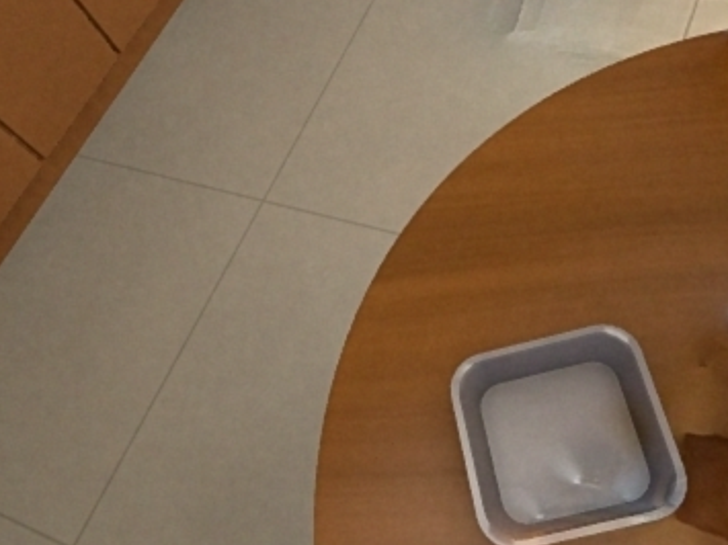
<question>The grey plastic container — depth? [centimetres]</question>
<answer>34.5</answer>
<question>Does a 5.1 centimetres opening suffice to grasp the grey plastic container across its width? Yes or no?</question>
<answer>No.</answer>
